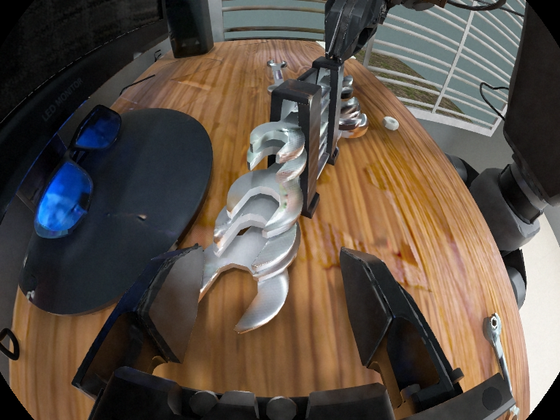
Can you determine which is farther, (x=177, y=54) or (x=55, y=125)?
(x=177, y=54)

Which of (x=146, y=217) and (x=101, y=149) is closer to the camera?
(x=146, y=217)

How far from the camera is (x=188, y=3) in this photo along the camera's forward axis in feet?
0.74

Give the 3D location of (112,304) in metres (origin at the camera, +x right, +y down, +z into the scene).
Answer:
(-0.089, 0.050, 0.087)

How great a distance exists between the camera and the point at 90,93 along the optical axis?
0.11 meters

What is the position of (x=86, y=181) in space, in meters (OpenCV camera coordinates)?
(-0.133, -0.019, 0.112)

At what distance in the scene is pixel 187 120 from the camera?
0.17m

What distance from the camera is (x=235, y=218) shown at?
0.309 feet

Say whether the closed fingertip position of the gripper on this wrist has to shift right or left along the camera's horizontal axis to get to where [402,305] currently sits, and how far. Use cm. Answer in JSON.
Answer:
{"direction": "right", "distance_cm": 3.7}

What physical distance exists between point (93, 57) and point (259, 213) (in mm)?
175

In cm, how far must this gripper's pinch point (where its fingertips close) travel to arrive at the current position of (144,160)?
11.1

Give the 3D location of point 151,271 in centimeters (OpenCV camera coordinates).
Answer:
(-4.2, 2.0, 6.2)

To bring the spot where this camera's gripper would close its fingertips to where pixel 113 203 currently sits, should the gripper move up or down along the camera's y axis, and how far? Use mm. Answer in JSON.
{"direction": "up", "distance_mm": 23}

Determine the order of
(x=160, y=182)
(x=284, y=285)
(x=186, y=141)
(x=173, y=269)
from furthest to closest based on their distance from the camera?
(x=186, y=141)
(x=160, y=182)
(x=284, y=285)
(x=173, y=269)

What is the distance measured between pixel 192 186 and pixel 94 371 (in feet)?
0.36

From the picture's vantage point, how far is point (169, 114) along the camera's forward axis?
17.4cm

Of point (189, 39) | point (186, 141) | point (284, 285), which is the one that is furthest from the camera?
point (189, 39)

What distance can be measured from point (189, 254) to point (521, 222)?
381 mm

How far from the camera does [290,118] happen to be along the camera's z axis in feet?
0.29

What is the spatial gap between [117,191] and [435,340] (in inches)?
6.74

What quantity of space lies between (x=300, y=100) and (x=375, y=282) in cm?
6.6

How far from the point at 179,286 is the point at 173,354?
0.077 feet

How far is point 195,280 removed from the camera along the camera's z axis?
0.08 metres

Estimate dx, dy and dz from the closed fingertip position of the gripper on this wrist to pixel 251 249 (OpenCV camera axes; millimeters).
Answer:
(-9, -1, 4)

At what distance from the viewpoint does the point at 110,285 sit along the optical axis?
0.09 m

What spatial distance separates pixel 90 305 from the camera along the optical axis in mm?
79

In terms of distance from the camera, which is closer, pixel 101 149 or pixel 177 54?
pixel 101 149
